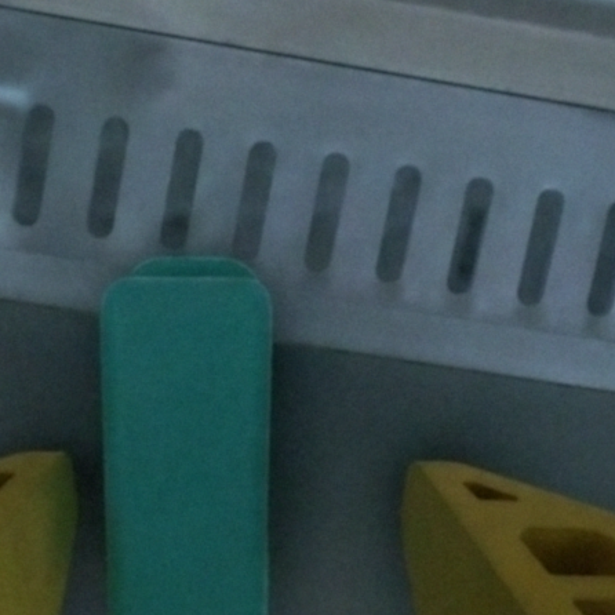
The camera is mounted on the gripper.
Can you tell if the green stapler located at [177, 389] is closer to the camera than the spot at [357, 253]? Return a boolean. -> true
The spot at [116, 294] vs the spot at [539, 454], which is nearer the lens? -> spot at [116, 294]
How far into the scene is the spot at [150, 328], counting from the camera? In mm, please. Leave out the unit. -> 73
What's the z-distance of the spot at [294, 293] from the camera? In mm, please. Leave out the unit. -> 100
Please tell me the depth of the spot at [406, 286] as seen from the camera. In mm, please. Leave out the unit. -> 103
